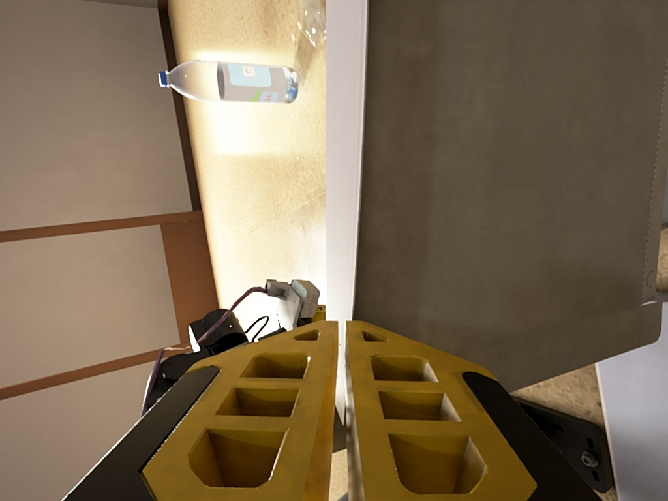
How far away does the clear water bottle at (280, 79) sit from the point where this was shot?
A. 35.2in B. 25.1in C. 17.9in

A

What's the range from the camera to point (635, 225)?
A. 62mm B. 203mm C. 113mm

B

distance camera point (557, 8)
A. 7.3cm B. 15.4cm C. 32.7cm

B

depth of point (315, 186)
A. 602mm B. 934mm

B

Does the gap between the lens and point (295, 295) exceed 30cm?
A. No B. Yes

B

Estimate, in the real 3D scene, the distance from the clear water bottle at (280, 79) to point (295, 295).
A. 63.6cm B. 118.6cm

A

